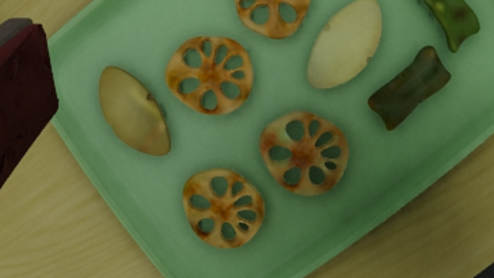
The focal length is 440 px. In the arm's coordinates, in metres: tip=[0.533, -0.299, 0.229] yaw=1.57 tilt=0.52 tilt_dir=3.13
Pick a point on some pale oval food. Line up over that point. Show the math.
Pale oval food: at (126, 107)
Where the gripper would land: (283, 86)
Error right in the picture ≈ -0.095 m
Error up in the picture ≈ -0.018 m
Picture right, in the arm's axes = (cos(yaw), sin(yaw)) = (cos(1.57), sin(1.57)) = (0.001, 1.000)
Picture up, in the arm's axes = (-sin(yaw), cos(yaw)) = (-1.000, 0.001)
Move = error right × picture right + error up × picture up = -0.095 × (0.001, 1.000) + (-0.018) × (-1.000, 0.001) = (0.018, -0.095) m
New position = tip + move = (0.533, -0.299) + (0.018, -0.095) = (0.551, -0.394) m
Distance to move = √(0.018² + (-0.095)²) = 0.097 m
Lined up before moving (within 0.02 m)? 0.097 ≥ 0.02, so no
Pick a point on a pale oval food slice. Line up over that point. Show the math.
Pale oval food slice: at (356, 22)
Where the gripper would land: (283, 86)
Error right in the picture ≈ 0.042 m
Error up in the picture ≈ 0.041 m
Picture right, in the arm's axes = (cos(yaw), sin(yaw)) = (cos(1.57), sin(1.57)) = (0.001, 1.000)
Picture up, in the arm's axes = (-sin(yaw), cos(yaw)) = (-1.000, 0.001)
Move = error right × picture right + error up × picture up = 0.042 × (0.001, 1.000) + 0.041 × (-1.000, 0.001) = (-0.041, 0.042) m
New position = tip + move = (0.533, -0.299) + (-0.041, 0.042) = (0.492, -0.257) m
Distance to move = √((-0.041)² + 0.042²) = 0.059 m
Lined up before moving (within 0.02 m)? 0.059 ≥ 0.02, so no
